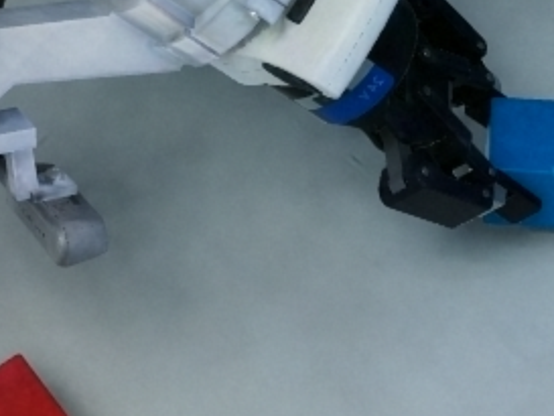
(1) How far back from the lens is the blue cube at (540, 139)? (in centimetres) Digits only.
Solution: 113.5
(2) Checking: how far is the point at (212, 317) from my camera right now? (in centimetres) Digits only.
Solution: 117.0
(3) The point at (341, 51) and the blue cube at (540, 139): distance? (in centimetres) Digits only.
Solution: 19.1
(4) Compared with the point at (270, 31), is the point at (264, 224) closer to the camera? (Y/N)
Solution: N
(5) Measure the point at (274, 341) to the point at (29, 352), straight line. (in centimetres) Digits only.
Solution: 13.3
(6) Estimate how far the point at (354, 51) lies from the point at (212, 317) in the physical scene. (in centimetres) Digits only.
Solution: 23.7
